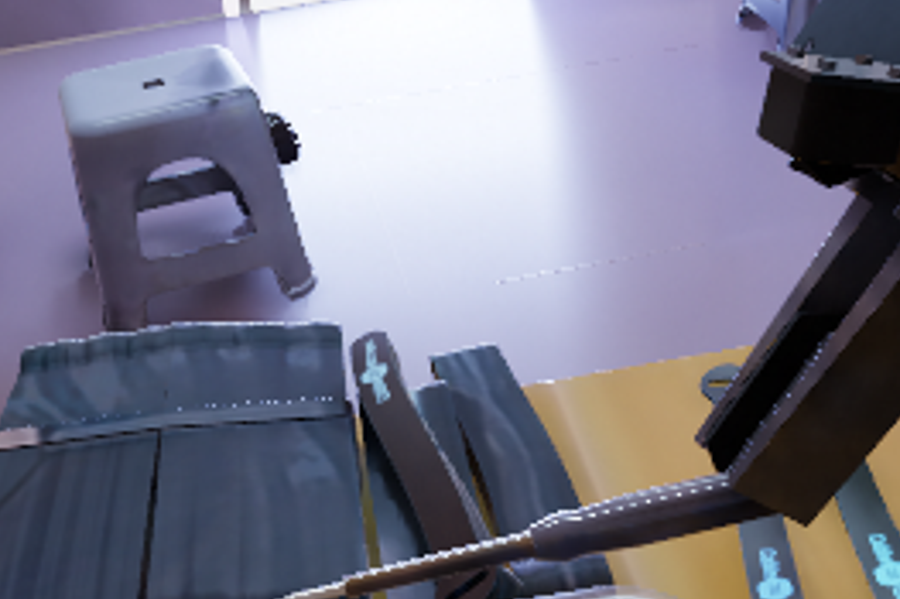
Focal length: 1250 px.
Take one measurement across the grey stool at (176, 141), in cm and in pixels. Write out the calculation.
True span ≈ 34.4 cm
Opposite edges: (159, 54), (205, 282)
Span in the image = √((205 − 159)² + (282 − 54)²) = 233 px
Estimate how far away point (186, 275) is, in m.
1.726
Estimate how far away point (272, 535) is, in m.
0.446
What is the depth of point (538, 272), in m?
1.783
